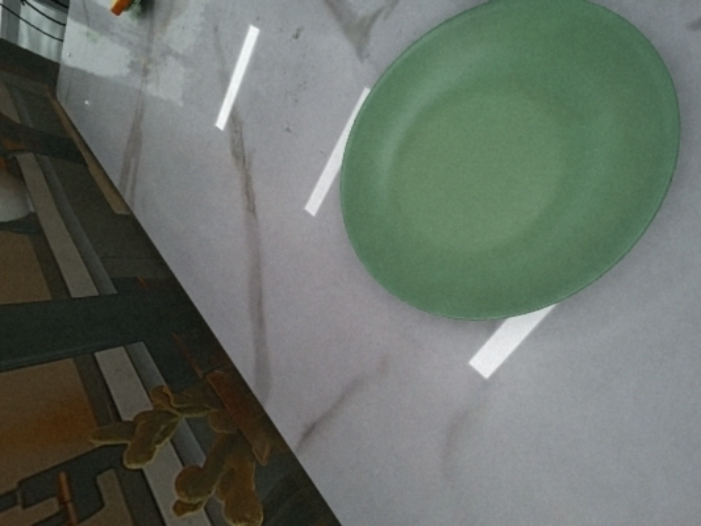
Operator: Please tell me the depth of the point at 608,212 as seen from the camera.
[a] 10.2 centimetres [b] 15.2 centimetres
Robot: b
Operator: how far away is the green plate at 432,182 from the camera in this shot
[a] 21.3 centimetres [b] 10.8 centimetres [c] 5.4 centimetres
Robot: a
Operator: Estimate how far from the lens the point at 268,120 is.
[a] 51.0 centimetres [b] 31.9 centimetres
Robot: b
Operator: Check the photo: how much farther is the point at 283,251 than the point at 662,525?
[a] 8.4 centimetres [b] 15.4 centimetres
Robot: b
